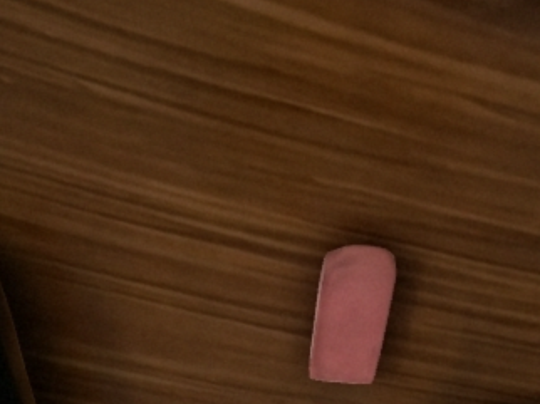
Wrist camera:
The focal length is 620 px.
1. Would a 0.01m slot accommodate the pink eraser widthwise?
no
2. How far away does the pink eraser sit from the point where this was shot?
The depth is 0.189m.
